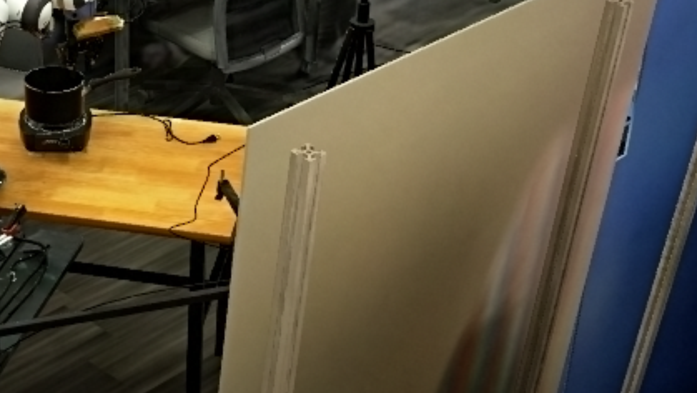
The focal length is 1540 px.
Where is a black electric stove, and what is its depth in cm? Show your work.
Pixel: (40, 134)
Endpoints: (20, 133), (91, 127)
Apparent size = sqrt((91 - 20)^2 + (133 - 127)^2) = 71 px
Real size: about 19.3 cm
Depth = focal length * real size / apparent size = 1540 * 19.3 / 71 = 418.6 cm
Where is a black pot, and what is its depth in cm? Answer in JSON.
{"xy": [47, 89], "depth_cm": 424.5}
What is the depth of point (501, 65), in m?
2.73
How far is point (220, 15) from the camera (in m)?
5.42
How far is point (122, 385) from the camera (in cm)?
448.4
